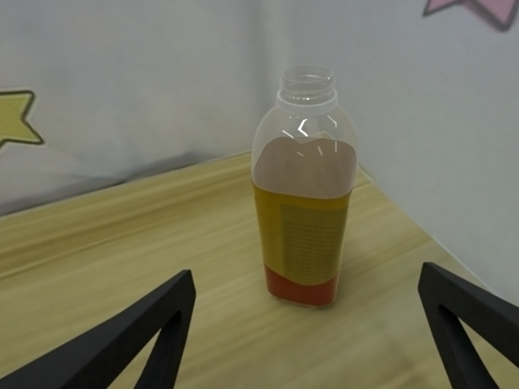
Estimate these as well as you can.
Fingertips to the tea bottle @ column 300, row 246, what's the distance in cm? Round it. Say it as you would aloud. six centimetres
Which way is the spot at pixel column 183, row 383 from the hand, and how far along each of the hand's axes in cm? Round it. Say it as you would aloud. left: seven centimetres, down: twelve centimetres, forward: three centimetres
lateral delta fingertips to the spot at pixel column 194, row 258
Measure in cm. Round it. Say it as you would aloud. left: nine centimetres
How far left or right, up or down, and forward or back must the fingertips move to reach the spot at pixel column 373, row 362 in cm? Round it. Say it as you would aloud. right: five centimetres, down: eleven centimetres, forward: four centimetres
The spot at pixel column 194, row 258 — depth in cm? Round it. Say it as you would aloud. twenty-six centimetres
